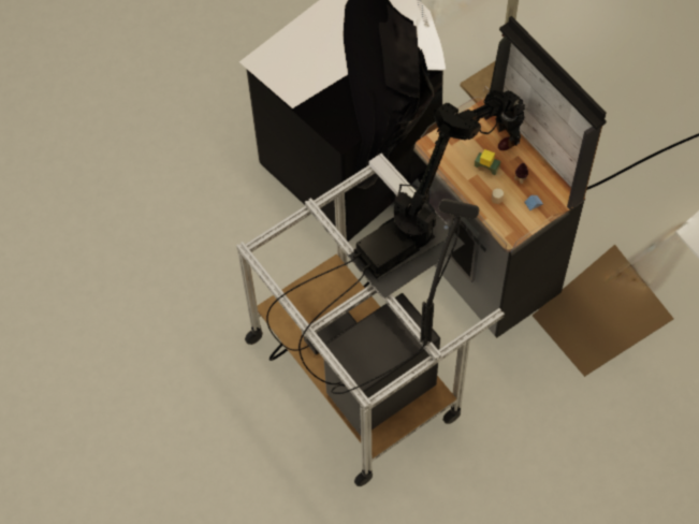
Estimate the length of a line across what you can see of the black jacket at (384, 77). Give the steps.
True span ≈ 21.7 cm
Endpoints: (349, 81), (429, 73)
Span in the image = √((429 − 349)² + (81 − 73)²) = 80 px
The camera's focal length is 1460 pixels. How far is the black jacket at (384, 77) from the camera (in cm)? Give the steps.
Distance = focal length × true span / span in the image = 1460 × 21.7 / 80 = 396.0 cm
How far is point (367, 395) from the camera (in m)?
3.58
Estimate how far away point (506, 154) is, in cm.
376.7
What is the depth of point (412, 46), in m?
3.94
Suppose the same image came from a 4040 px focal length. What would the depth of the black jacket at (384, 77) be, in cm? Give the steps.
Distance = focal length × true span / span in the image = 4040 × 21.7 / 80 = 1095.8 cm
